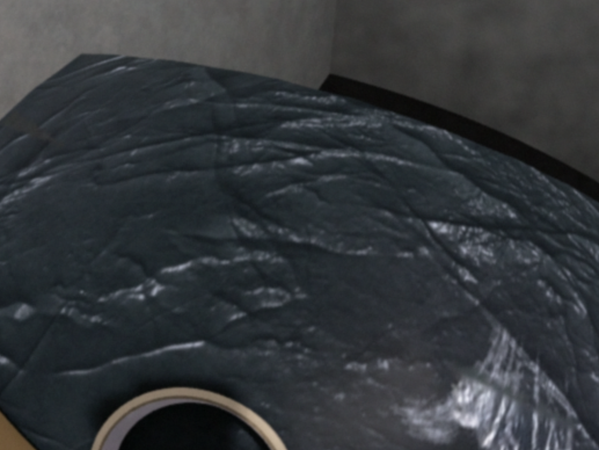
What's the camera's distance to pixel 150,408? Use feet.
about 0.4 ft
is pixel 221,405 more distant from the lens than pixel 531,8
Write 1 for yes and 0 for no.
0
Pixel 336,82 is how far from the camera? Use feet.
about 5.1 ft
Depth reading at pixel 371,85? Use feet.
about 5.1 ft
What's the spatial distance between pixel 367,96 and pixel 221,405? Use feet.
about 5.1 ft
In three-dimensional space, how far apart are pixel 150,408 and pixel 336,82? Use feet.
about 5.4 ft
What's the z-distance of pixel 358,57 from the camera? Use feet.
about 4.8 ft
